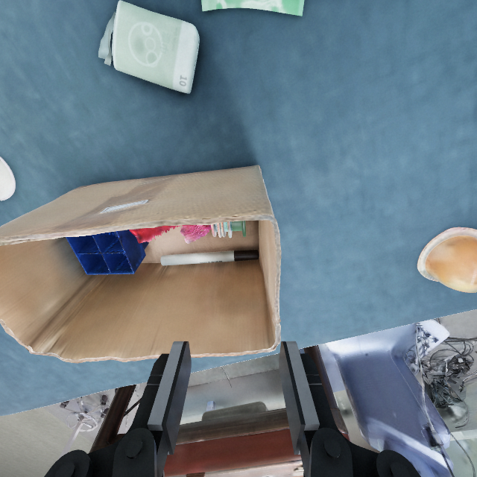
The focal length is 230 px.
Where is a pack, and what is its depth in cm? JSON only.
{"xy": [146, 31], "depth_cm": 21.5}
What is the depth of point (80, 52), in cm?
24.1
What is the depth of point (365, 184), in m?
0.30
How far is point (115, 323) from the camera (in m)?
0.26
